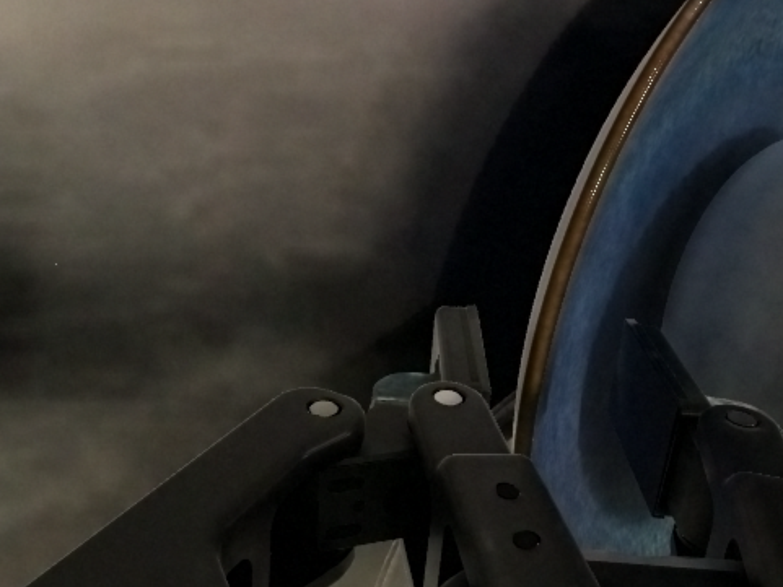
What side-to-side motion aligns the claw with the spot at column 770, row 234?
[1] right: 5 centimetres
[2] left: 5 centimetres
[1] right: 5 centimetres
How far ahead along the tool axis is the spot at column 770, row 234 from the TCP, in centimetres? Roughly is fine.
2 centimetres
How much more must the gripper move forward for its fingers to be level with the spot at column 510, row 391, in centimetres? Roughly is fine.
2 centimetres
In camera terms, does the TCP go up or down to point at the spot at column 770, row 234?
[1] down
[2] up
[2] up
I want to point straight at the spot at column 510, row 391. In my camera view, up or down?
[1] up
[2] down
[2] down
